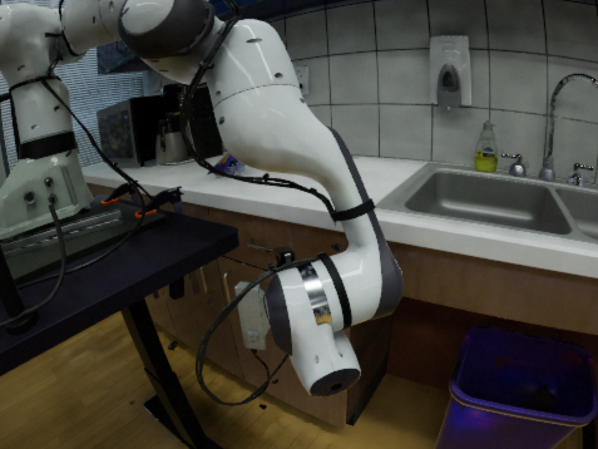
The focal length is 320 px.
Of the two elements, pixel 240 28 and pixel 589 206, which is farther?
pixel 589 206

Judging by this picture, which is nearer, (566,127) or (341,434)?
(566,127)

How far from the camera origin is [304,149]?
1.112ft

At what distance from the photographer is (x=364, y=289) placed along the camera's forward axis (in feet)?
1.185

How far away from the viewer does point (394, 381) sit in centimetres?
116.6

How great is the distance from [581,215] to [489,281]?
0.541 metres

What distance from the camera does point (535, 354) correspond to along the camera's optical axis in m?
0.650

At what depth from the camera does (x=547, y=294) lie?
0.430 m

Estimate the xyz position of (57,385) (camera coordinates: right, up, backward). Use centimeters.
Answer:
(-118.6, -79.2, -108.8)

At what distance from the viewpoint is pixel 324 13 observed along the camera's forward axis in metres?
1.052

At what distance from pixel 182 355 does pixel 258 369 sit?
0.565 m

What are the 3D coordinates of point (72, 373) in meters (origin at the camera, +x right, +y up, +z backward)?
(-1.144, -0.752, -1.184)

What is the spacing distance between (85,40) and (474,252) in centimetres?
71.2

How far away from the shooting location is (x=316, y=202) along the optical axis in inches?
26.16

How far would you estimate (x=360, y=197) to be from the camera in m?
0.369

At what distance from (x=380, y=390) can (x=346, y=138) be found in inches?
40.29

